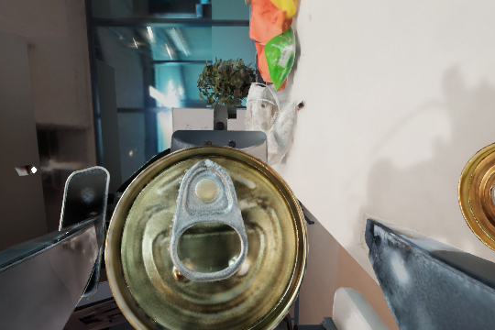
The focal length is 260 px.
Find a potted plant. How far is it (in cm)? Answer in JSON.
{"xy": [238, 80], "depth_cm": 90.5}
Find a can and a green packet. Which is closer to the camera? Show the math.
Can: at (226, 258), depth: about 7.2 cm
Green packet: at (280, 67), depth: about 65.2 cm
Depths: 7.2 < 65.2
Closer: can
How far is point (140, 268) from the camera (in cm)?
7.0
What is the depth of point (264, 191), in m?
0.076
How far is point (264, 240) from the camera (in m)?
0.073
